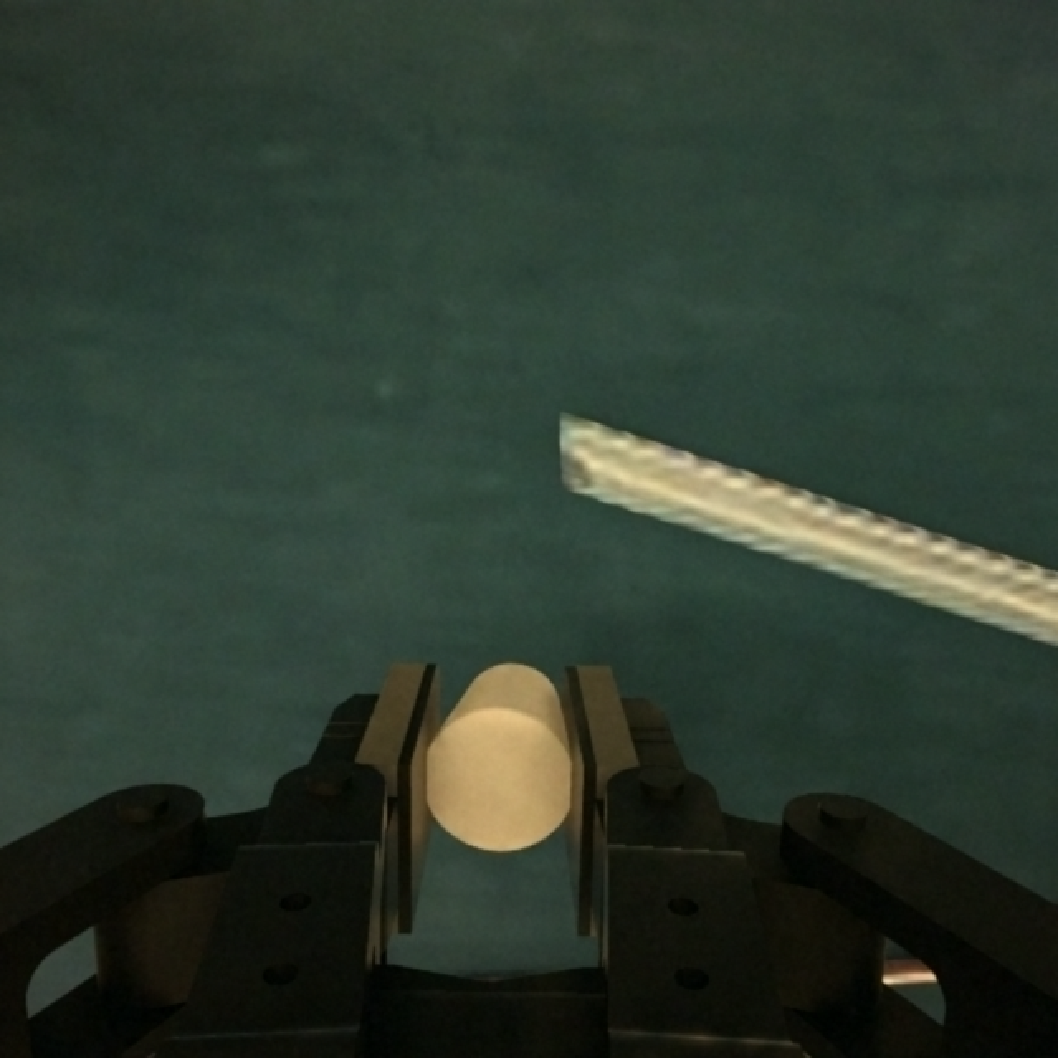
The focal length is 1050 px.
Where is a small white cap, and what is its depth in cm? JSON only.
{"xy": [490, 764], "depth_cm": 14.1}
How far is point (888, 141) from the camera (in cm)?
20.9
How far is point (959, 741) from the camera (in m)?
0.219
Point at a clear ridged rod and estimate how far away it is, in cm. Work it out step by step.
Location: (862, 544)
Edges: (797, 563), (819, 496)
Size in pixels = √((819 − 797)² + (563 − 496)²) = 71 px
True size ≈ 1.4 cm
Depth = focal length × true size ÷ size in pixels = 1050 × 1.4 ÷ 71 = 20.7 cm
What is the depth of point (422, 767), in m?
0.135
